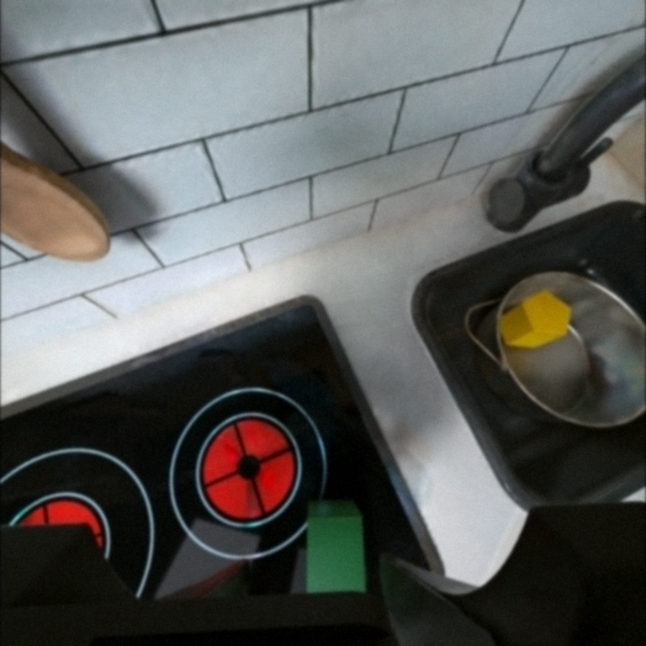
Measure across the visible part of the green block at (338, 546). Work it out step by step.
True span ≈ 2.6 cm
Edges: (307, 546), (364, 546)
Apparent span = 364 − 307 = 57 px
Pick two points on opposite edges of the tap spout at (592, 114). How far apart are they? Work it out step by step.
True span ≈ 2.0 cm
Edges: (583, 105), (606, 130)
Apparent span = √((606 − 583)² + (130 − 105)²) = 34 px
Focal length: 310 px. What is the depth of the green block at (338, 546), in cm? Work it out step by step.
Distance from the camera = focal length × true span ÷ apparent span = 310 × 2.6 ÷ 57 = 14.1 cm
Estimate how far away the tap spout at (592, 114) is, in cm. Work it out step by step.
Distance from the camera = focal length × true span ÷ apparent span = 310 × 2.0 ÷ 34 = 18.2 cm
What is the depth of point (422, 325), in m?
0.222
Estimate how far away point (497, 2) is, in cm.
13.2
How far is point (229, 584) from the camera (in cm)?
10.2
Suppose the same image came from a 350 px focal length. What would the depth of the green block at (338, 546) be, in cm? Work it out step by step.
Distance from the camera = focal length × true span ÷ apparent span = 350 × 2.6 ÷ 57 = 16.0 cm
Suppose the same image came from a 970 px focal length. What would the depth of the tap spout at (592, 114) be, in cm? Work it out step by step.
Distance from the camera = focal length × true span ÷ apparent span = 970 × 2.0 ÷ 34 = 57.1 cm
